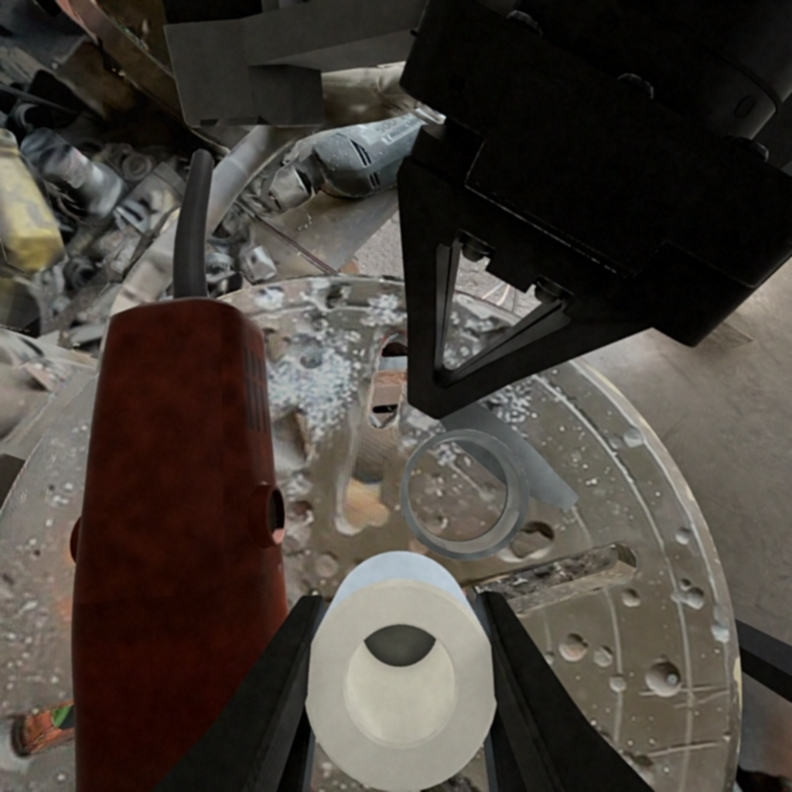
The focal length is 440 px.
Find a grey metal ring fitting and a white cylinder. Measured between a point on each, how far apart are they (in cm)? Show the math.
Grey metal ring fitting: pixel (492, 445), depth ≈ 13.9 cm
White cylinder: pixel (367, 676), depth ≈ 9.4 cm
Offset in the image plane ≈ 5.8 cm
Depth offset = 13.9 - 9.4 = 4.5 cm
Total distance = √(offset in the image plane² + depth offset²) = √(5.8² + 4.5²) = 7.3 cm
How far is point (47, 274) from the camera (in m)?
0.507
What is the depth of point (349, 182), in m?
0.504
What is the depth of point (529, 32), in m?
0.058
